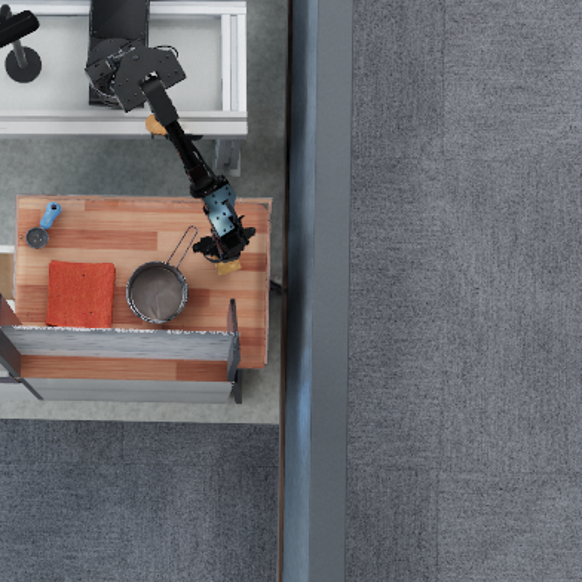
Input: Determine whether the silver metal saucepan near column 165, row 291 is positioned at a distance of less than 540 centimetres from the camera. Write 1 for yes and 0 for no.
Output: 1
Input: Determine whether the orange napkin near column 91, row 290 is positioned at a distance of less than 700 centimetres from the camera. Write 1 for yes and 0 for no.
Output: 1
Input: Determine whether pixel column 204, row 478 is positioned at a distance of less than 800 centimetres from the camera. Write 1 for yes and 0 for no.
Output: 1
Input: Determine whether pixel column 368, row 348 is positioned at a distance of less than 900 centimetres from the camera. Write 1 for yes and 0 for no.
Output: 1
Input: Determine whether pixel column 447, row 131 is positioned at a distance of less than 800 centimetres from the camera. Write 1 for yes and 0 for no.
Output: 1
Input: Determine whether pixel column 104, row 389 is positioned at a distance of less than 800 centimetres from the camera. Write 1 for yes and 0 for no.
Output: 1
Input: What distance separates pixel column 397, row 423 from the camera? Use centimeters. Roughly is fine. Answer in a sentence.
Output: In camera coordinates, pixel column 397, row 423 has a depth of 375 centimetres.
